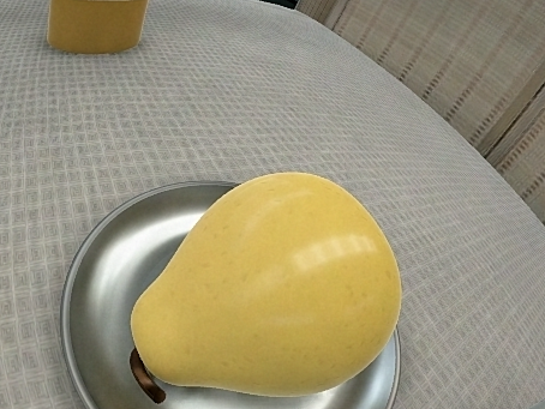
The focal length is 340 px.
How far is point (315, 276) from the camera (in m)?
0.078
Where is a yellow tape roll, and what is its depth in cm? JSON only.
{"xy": [120, 10], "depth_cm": 22.0}
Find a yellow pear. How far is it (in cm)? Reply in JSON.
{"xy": [256, 320], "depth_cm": 7.7}
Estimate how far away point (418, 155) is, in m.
0.340
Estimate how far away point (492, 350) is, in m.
0.186
